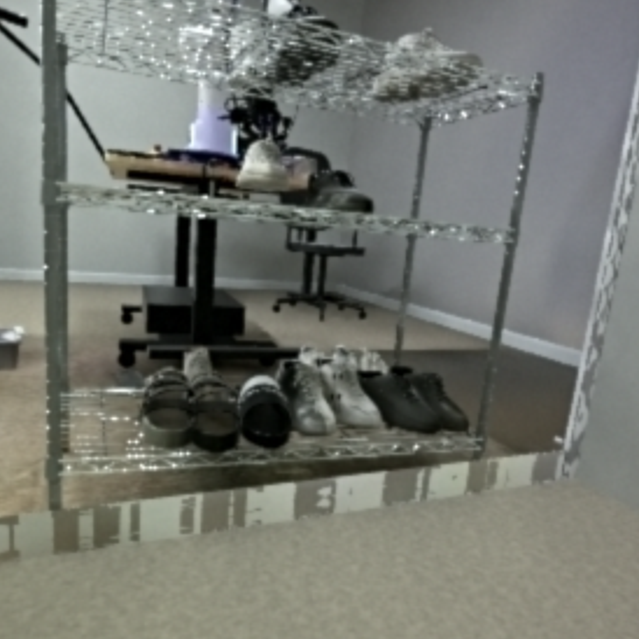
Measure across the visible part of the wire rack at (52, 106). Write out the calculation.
Real size ~ 99.4 cm
Opposite edges: (44, 239), (519, 233)
Size in pixels = sqrt((519 - 44)**2 + (239 - 233)**2) = 475 px
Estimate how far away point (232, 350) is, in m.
1.921
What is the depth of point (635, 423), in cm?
116.6
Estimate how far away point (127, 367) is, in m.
1.936
